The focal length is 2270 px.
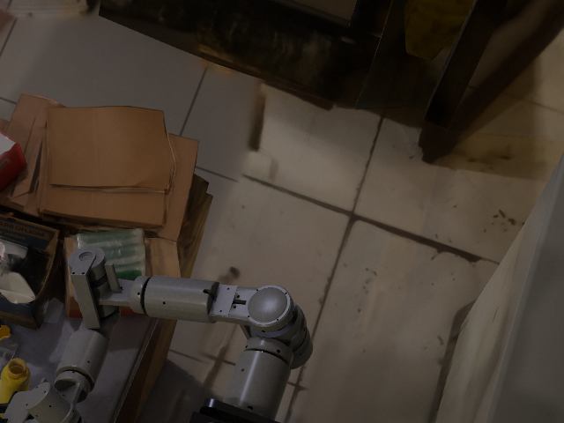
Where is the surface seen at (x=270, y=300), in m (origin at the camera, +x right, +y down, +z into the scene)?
(-0.019, 0.150, 3.847)

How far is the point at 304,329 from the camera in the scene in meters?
3.886

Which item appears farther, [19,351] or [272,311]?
[19,351]

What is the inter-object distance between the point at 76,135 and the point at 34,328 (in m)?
0.394

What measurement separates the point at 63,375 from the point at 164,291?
22.5 cm

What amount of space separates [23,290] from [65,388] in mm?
478

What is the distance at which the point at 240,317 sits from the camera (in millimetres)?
3851

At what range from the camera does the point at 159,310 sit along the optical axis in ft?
12.801

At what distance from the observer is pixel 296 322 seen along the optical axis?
386.3 cm

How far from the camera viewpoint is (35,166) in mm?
4476

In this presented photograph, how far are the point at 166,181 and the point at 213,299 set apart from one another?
0.639 m

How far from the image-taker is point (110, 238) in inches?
172.21

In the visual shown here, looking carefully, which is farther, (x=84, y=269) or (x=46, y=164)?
(x=46, y=164)

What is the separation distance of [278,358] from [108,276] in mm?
342

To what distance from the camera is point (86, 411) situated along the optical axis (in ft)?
14.280

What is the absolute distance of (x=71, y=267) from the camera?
392.1 centimetres

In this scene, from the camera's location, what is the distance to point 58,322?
4429 mm

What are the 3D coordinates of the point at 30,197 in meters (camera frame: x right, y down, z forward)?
(-0.494, -0.027, 4.451)

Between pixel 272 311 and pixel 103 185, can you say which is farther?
pixel 103 185

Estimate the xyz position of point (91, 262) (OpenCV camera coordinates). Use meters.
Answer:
(-0.330, 0.088, 3.918)

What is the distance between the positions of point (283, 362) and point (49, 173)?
83.6 cm
